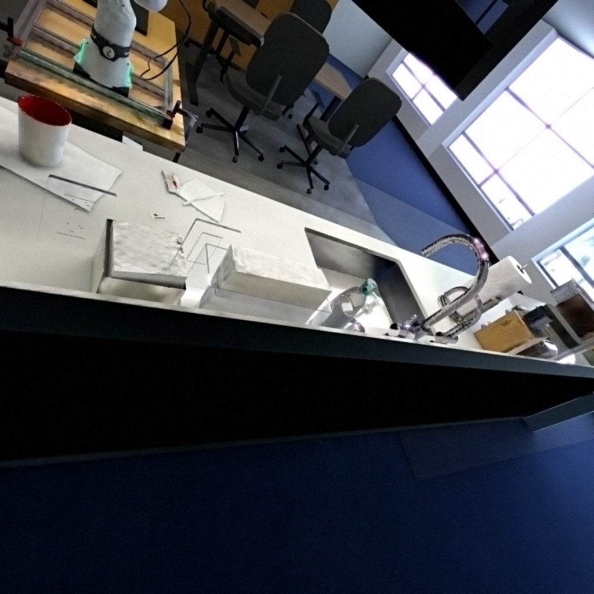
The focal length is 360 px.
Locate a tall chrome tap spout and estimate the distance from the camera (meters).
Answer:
[471, 243], 1.034 meters

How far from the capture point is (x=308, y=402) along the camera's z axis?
1304mm

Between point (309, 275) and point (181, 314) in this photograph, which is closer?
point (181, 314)

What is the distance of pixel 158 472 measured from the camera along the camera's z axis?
1348 millimetres

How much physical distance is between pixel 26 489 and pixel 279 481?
937 millimetres

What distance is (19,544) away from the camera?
1.037m

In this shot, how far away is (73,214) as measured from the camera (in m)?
0.754

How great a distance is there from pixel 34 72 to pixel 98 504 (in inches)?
56.04

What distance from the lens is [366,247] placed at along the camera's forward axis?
147.8 centimetres

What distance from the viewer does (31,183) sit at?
29.08 inches

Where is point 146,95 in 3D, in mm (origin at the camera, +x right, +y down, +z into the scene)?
(-604, -809, 1429)

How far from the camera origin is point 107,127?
2.011 m

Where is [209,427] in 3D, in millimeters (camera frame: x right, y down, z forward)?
(-310, 463, 1266)

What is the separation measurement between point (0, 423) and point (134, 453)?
21.61 inches

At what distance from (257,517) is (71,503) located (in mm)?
686

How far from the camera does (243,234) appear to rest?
1.051m

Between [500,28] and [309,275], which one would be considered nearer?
[500,28]

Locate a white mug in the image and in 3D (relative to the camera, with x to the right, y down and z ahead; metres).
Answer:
(44, 151), at (-0.527, -0.304, 0.745)

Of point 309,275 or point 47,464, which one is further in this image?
point 47,464
